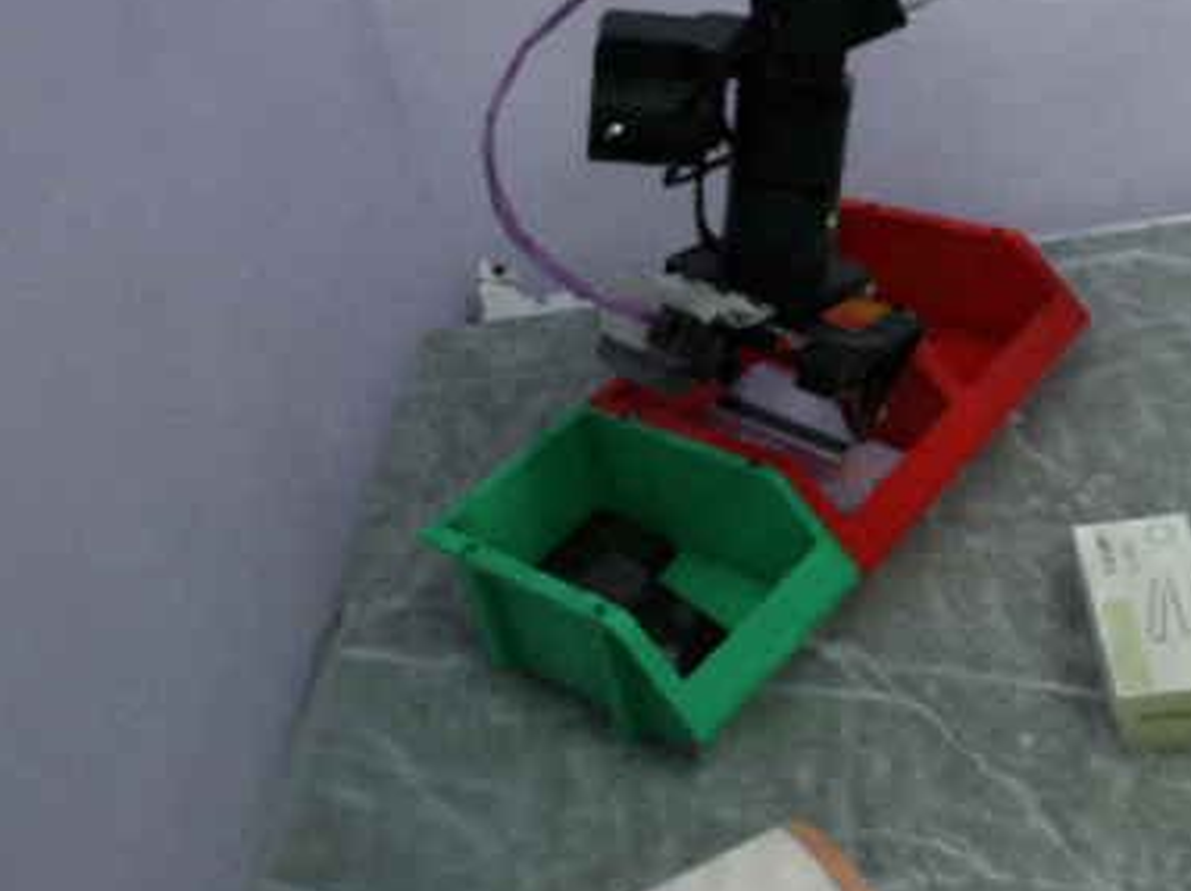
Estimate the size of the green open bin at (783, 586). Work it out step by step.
Real span ~ 15.5 cm
Edges: (533, 668), (745, 456)
Span in pixels = sqrt((745 - 533)**2 + (668 - 456)**2) = 300 px
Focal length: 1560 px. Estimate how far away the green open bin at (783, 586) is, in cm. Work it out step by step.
Depth = focal length * real span / span in pixels = 1560 * 15.5 / 300 = 80.6 cm
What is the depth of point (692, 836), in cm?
70.2
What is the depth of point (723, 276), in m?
0.783
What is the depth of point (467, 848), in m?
0.720
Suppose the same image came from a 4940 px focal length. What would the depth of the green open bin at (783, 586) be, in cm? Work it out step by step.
Depth = focal length * real span / span in pixels = 4940 * 15.5 / 300 = 255.2 cm
